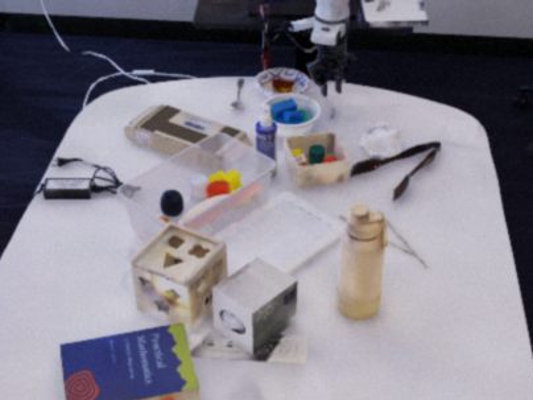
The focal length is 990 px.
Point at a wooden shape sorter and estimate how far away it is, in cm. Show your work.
Pixel: (188, 260)
Opposite edges: (157, 317), (194, 229)
Apparent span = sqrt((194 - 157)^2 + (317 - 229)^2) = 95 px
True span ≈ 19.7 cm
Depth = focal length * true span / apparent span = 990 * 19.7 / 95 = 205.3 cm
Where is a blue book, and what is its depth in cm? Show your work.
Pixel: (144, 355)
Opposite edges: (64, 387), (192, 364)
Apparent span = sqrt((192 - 64)^2 + (387 - 364)^2) = 130 px
True span ≈ 24.0 cm
Depth = focal length * true span / apparent span = 990 * 24.0 / 130 = 182.8 cm
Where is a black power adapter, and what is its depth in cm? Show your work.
Pixel: (49, 188)
Opposite edges: (39, 188), (109, 188)
Apparent span = 109 - 39 = 70 px
True span ≈ 16.0 cm
Depth = focal length * true span / apparent span = 990 * 16.0 / 70 = 226.3 cm
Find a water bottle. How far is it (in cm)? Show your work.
Pixel: (352, 260)
Opposite edges: (337, 272), (382, 275)
Apparent span = sqrt((382 - 337)^2 + (275 - 272)^2) = 45 px
True span ≈ 9.0 cm
Depth = focal length * true span / apparent span = 990 * 9.0 / 45 = 198.0 cm
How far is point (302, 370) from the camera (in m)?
1.957
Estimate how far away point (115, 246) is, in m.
2.217
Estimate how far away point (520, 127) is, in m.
3.984
